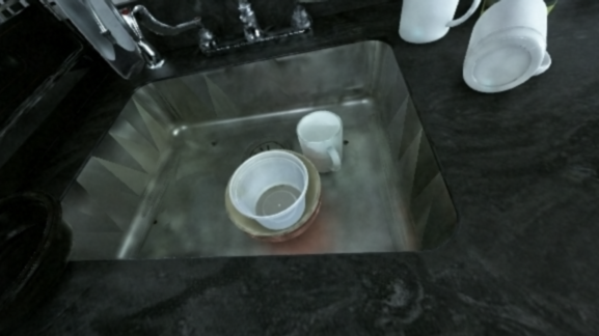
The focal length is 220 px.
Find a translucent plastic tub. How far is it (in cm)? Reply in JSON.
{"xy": [252, 190], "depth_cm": 38.2}
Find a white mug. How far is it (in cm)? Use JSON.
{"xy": [500, 60], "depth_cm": 24.8}
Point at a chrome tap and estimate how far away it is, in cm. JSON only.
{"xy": [147, 20], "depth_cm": 42.5}
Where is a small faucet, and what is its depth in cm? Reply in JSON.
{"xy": [154, 57], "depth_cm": 49.9}
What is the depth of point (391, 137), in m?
0.413
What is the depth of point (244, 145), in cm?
53.8
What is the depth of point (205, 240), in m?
0.418
